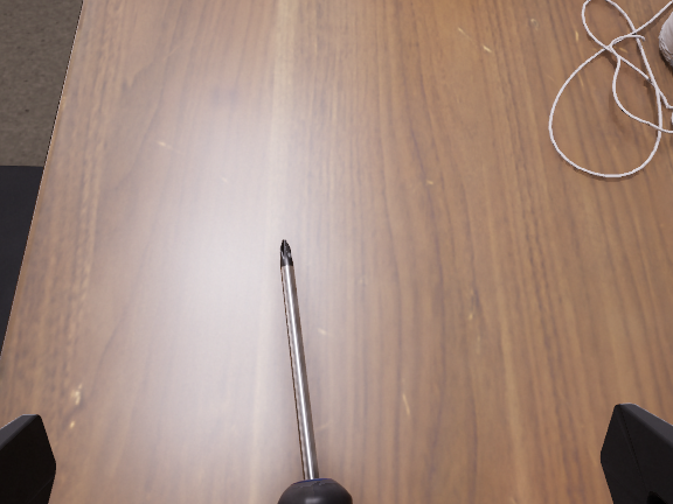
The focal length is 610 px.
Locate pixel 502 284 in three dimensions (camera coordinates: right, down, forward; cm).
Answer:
(7.6, 1.5, 28.4)

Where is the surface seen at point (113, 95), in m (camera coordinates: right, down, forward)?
(-0.115, -0.081, 0.310)

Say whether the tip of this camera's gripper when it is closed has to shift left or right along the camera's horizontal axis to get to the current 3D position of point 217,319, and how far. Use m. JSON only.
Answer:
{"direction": "left", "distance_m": 0.050}

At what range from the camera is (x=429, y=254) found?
0.287m

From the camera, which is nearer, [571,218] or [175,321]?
[175,321]

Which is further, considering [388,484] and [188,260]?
[188,260]

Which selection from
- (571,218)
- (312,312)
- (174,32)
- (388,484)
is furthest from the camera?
(174,32)

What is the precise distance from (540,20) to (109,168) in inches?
9.87

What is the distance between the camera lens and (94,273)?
0.270 m

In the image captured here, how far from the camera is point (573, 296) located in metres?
0.284

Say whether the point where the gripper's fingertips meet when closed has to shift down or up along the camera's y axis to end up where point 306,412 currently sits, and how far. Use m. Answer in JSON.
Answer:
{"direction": "down", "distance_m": 0.030}

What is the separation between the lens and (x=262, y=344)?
0.863ft

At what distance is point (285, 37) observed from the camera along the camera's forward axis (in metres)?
0.334

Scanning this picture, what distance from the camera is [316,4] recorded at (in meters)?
0.345

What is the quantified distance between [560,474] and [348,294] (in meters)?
0.113

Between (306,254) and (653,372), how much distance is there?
160mm

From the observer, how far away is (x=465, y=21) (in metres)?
0.348

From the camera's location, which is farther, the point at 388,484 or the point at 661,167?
the point at 661,167

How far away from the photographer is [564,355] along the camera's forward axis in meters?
0.272

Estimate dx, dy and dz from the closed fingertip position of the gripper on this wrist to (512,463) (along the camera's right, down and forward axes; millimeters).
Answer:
(73, 53, 142)

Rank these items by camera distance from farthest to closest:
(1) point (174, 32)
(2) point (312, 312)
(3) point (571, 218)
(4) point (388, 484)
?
1. (1) point (174, 32)
2. (3) point (571, 218)
3. (2) point (312, 312)
4. (4) point (388, 484)

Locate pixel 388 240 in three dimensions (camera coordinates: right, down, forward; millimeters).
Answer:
(24, -5, 288)

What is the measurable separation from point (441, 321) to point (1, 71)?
55.97 inches

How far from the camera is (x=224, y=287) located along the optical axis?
0.893 ft

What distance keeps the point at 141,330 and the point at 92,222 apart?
0.194 ft

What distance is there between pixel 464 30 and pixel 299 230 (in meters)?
0.155

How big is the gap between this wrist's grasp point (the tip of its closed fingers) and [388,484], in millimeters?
149
